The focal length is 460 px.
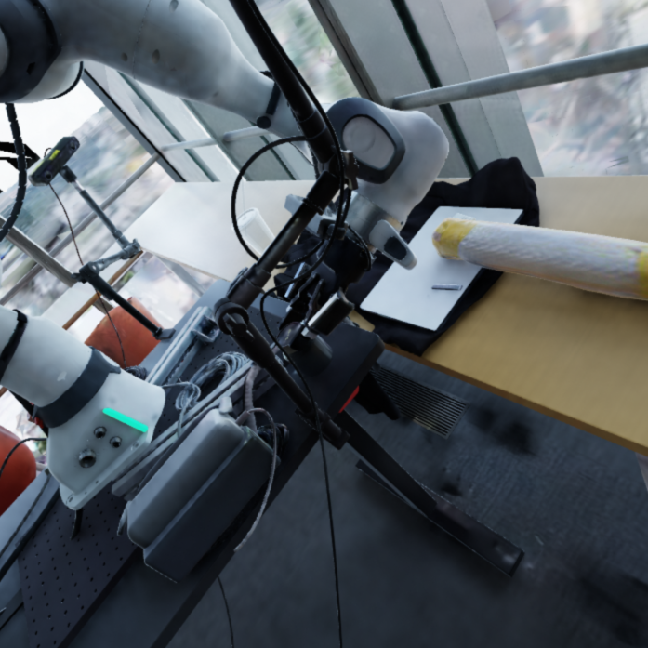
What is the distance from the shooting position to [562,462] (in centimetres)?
127.2

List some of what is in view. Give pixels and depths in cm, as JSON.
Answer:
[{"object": "dark grey box", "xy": [226, 458], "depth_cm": 59.6}, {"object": "white tube", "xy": [500, 244], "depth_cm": 74.1}, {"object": "grey cable coil", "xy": [192, 387], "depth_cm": 80.9}]

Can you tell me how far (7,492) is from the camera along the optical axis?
6.054 ft

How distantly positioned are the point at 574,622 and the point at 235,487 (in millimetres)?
941

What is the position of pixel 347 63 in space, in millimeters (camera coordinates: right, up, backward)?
(55, 617, -1072)

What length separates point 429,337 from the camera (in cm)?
77.9

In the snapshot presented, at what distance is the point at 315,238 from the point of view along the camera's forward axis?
1162 mm

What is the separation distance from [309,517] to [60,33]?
4.987ft

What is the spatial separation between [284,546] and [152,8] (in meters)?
1.571

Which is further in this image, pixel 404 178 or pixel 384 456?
pixel 384 456

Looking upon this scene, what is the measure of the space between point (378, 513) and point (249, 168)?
4.834 feet

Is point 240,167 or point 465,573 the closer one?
point 465,573

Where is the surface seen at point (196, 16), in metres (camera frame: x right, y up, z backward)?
(-0.135, 0.326, -0.478)

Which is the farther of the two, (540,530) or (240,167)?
(240,167)

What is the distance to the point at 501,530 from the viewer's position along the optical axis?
125.1cm

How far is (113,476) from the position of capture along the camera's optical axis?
712 mm

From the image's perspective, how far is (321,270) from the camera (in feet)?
2.181

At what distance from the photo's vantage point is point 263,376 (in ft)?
2.370
